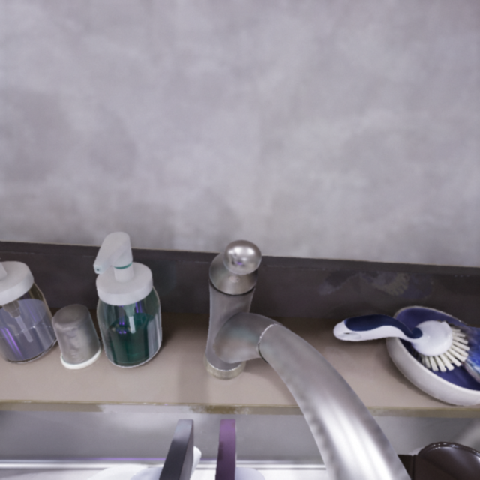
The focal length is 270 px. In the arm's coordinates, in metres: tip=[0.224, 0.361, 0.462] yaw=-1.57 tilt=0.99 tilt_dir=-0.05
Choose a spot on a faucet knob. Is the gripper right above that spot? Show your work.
Faucet knob: pixel (233, 262)
Going straight down, the gripper lands: below the image
Offset right in the image ≈ 0.008 m
Offset up in the image ≈ 0.083 m
Image right, in the arm's axes = (cos(yaw), sin(yaw)) = (cos(-1.57), sin(-1.57)) = (0.001, -1.000)
Image up, in the arm's axes = (-sin(yaw), cos(yaw)) = (1.000, 0.001)
Move = offset right × image right + offset up × image up = 0.008 × (0.001, -1.000) + 0.083 × (1.000, 0.001) = (0.083, -0.008) m
Target = tip + move = (0.224, 0.361) + (0.083, -0.008) = (0.307, 0.353) m
Length of the move = √(0.083² + (-0.008)²) = 0.083 m
Lined up (within 0.02 m)? 0.083 ≥ 0.02, so no
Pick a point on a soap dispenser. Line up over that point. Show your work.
Soap dispenser: pixel (138, 339)
Going straight down, the gripper lands: below the image
Offset right in the image ≈ -0.092 m
Offset up in the image ≈ 0.140 m
Image right, in the arm's axes = (cos(yaw), sin(yaw)) = (cos(-1.57), sin(-1.57)) = (0.001, -1.000)
Image up, in the arm's axes = (-sin(yaw), cos(yaw)) = (1.000, 0.001)
Move = offset right × image right + offset up × image up = -0.092 × (0.001, -1.000) + 0.140 × (1.000, 0.001) = (0.140, 0.092) m
Target = tip + move = (0.224, 0.361) + (0.140, 0.092) = (0.364, 0.453) m
Length of the move = √(0.140² + 0.092²) = 0.168 m
Lined up before moving (within 0.02 m)? 0.168 ≥ 0.02, so no
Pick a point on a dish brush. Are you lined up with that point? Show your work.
Dish brush: pixel (372, 327)
Going straight down, the gripper lands: below the image
Offset right in the image ≈ 0.199 m
Offset up in the image ≈ 0.175 m
Image right, in the arm's axes = (cos(yaw), sin(yaw)) = (cos(-1.57), sin(-1.57)) = (0.001, -1.000)
Image up, in the arm's axes = (-sin(yaw), cos(yaw)) = (1.000, 0.001)
Move = offset right × image right + offset up × image up = 0.199 × (0.001, -1.000) + 0.175 × (1.000, 0.001) = (0.175, -0.199) m
Target = tip + move = (0.224, 0.361) + (0.175, -0.199) = (0.399, 0.162) m
Length of the move = √(0.175² + (-0.199)²) = 0.265 m
Lined up (within 0.02 m)? 0.265 ≥ 0.02, so no
